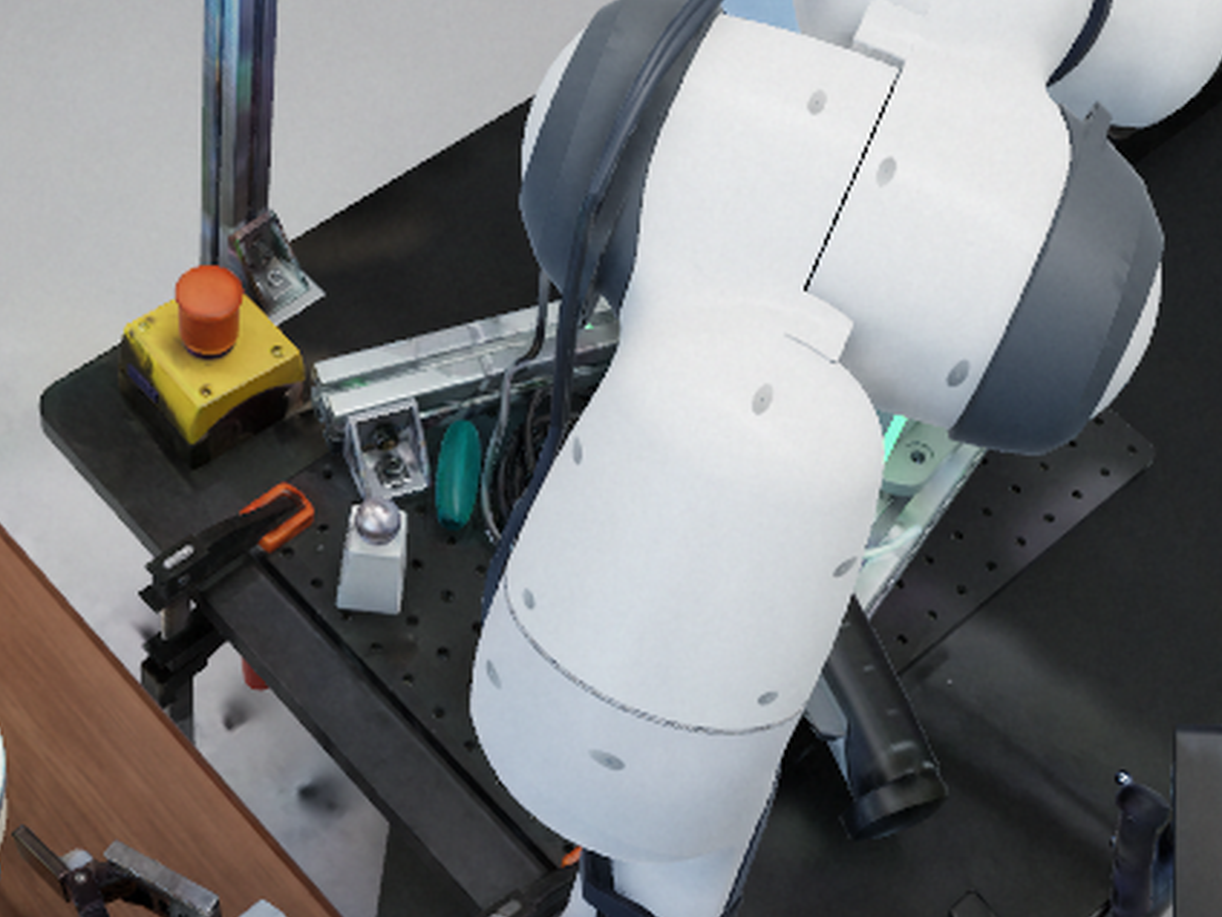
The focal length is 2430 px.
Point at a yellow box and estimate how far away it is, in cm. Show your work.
Location: (200, 393)
Endpoints: (157, 308), (260, 432)
Span in pixels = √((260 - 157)² + (432 - 308)²) = 161 px
Physical span ≈ 9.2 cm
Depth = focal length · physical span / span in pixels = 2430 · 9.2 / 161 = 138.9 cm
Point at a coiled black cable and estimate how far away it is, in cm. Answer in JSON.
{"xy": [505, 503], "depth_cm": 134.1}
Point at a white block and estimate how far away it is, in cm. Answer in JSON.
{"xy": [370, 557], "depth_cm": 127.7}
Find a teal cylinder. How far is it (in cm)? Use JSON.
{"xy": [451, 485], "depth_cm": 134.3}
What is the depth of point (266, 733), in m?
2.084
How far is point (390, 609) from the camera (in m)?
1.314
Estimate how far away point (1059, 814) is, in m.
1.295
